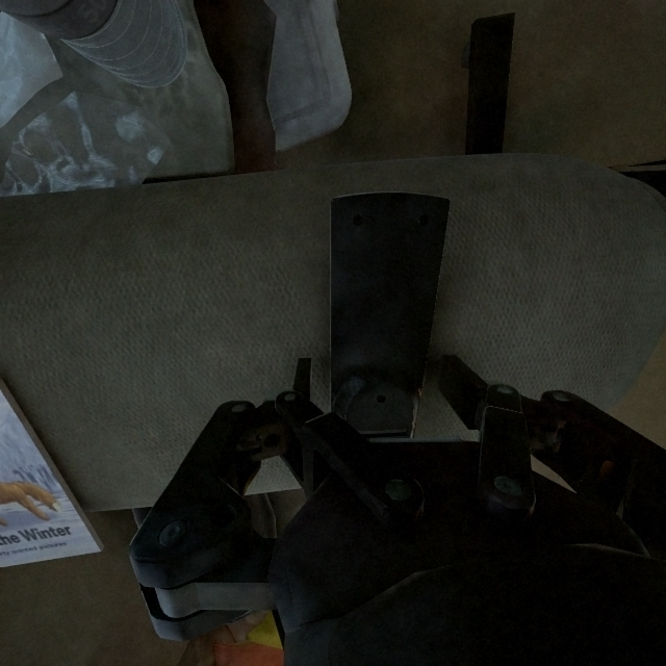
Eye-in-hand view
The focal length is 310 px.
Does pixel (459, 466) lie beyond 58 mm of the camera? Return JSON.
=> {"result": true}
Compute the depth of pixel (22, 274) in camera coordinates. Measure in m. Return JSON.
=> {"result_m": 0.151}
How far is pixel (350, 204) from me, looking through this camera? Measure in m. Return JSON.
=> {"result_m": 0.121}
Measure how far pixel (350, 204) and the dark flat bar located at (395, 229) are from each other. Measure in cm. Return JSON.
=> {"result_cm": 2.1}
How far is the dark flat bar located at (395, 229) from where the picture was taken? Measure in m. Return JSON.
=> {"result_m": 0.125}
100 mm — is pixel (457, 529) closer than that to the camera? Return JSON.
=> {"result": true}
